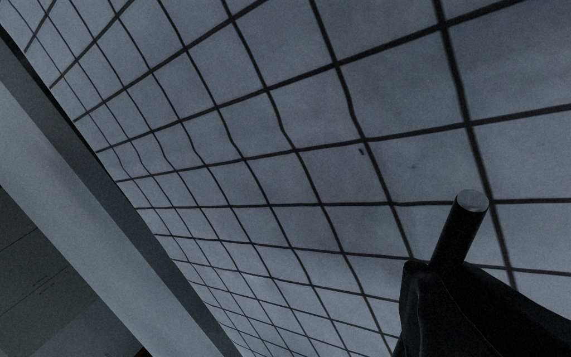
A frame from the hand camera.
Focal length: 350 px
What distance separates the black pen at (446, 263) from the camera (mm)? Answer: 100 mm
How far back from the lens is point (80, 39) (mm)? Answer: 272 mm
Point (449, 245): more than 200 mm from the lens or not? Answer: nope
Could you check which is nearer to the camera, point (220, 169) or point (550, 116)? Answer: point (550, 116)
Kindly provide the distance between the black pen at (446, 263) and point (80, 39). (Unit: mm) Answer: 301 mm
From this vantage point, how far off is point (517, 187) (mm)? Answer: 141 mm
